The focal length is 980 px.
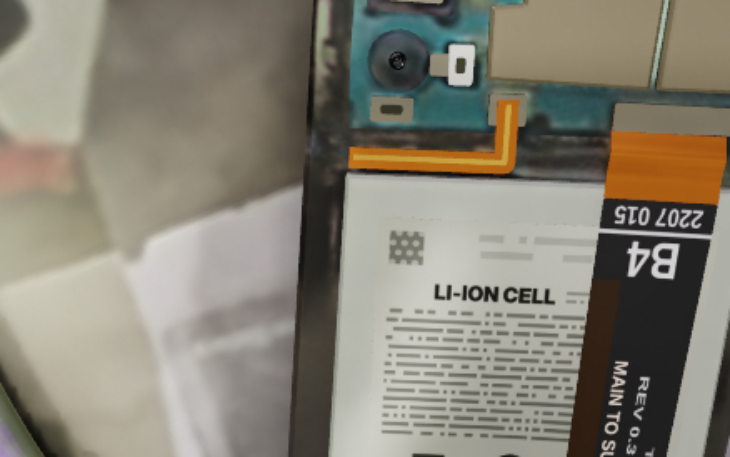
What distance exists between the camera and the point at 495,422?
0.532ft

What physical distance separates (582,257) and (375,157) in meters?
0.036

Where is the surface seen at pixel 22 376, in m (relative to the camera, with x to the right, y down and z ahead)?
(-0.058, 0.025, 0.166)

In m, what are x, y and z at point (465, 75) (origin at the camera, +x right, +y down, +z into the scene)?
(0.015, -0.022, 0.145)

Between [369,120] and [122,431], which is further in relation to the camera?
[122,431]

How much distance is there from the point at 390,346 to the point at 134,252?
0.146 ft

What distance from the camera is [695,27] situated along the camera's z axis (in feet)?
0.471

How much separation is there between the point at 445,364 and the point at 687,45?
0.061 metres

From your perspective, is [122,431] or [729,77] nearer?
[729,77]

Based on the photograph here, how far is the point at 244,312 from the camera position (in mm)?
163

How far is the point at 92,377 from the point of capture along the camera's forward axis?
0.545 ft

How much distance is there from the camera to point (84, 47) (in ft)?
0.490

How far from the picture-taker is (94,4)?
147mm

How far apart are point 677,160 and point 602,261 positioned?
0.062 ft

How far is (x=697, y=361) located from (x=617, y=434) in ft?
0.058

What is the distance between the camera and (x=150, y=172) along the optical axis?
0.155 meters

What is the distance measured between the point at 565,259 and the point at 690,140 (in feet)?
0.084

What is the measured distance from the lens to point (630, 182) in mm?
150

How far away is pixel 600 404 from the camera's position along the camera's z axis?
0.529 ft

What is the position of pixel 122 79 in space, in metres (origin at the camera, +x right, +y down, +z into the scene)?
(-0.037, -0.023, 0.151)
